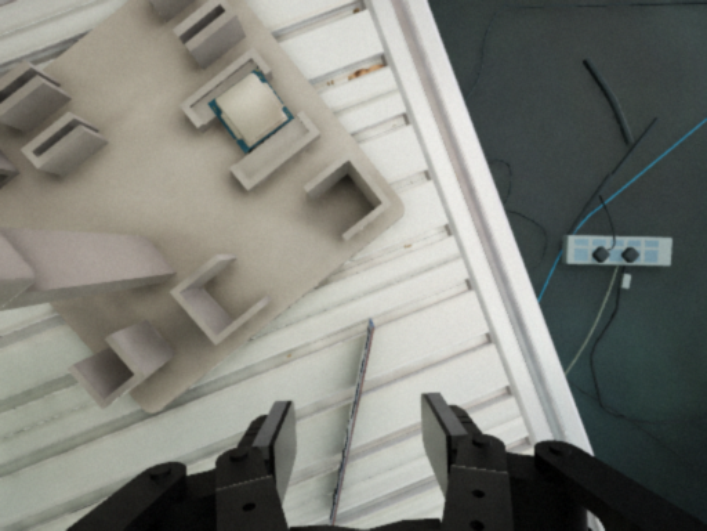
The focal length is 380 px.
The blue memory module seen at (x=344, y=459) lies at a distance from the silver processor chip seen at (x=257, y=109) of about 21.9 cm.
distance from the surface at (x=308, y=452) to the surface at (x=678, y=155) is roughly 133.4 cm
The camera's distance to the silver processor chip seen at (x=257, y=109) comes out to 23.0 cm.
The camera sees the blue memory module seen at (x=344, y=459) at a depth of 23.6 cm.
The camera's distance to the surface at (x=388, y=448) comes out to 26.4 cm.
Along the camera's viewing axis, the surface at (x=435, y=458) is 12.7 cm out.
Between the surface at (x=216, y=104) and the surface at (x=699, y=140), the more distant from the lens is the surface at (x=699, y=140).
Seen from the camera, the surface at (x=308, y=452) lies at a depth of 26.1 cm.
